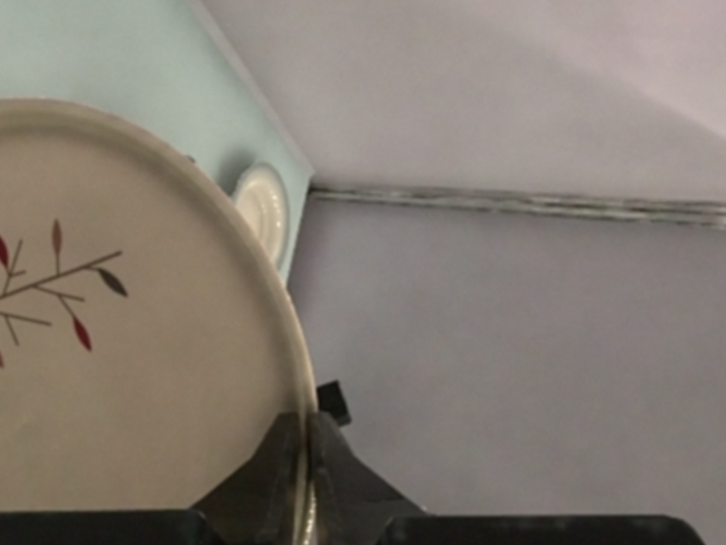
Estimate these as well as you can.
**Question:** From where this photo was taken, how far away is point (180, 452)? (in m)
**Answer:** about 0.157 meters

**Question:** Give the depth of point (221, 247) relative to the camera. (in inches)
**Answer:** about 6.1 inches

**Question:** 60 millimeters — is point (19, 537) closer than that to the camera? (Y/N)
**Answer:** Y

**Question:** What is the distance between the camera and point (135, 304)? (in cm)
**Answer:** about 16.0 centimeters

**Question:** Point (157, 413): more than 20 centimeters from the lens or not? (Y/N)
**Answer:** N

